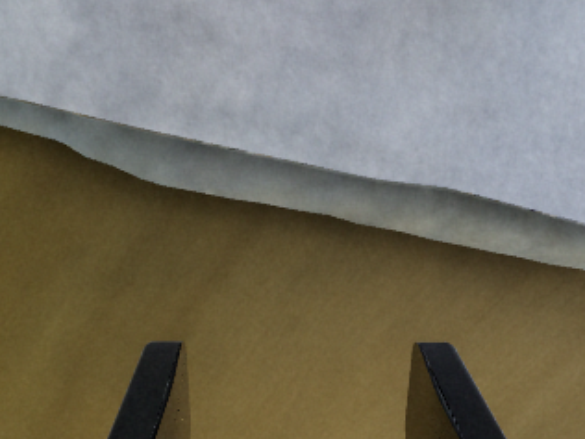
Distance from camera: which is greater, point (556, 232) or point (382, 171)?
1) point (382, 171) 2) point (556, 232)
2)
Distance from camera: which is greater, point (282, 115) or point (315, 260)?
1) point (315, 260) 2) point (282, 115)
1)
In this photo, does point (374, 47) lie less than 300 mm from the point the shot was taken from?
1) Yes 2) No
1)
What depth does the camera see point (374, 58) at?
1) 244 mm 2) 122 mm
2)
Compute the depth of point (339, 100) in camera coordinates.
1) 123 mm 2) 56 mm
1)
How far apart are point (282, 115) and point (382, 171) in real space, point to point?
27 mm
